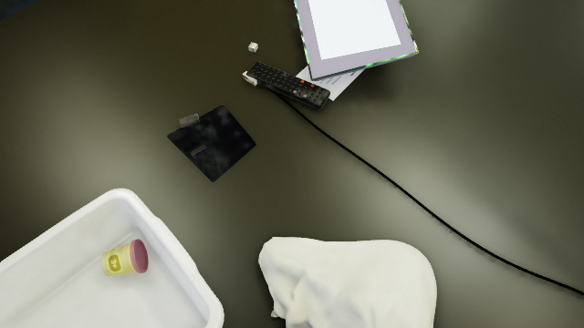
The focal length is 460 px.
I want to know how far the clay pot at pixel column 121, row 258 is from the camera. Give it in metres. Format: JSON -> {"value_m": 0.678}
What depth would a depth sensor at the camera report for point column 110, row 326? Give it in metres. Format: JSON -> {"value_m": 0.672}
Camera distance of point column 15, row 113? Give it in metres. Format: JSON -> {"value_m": 0.884}
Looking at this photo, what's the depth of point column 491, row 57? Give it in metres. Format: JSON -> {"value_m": 0.912}
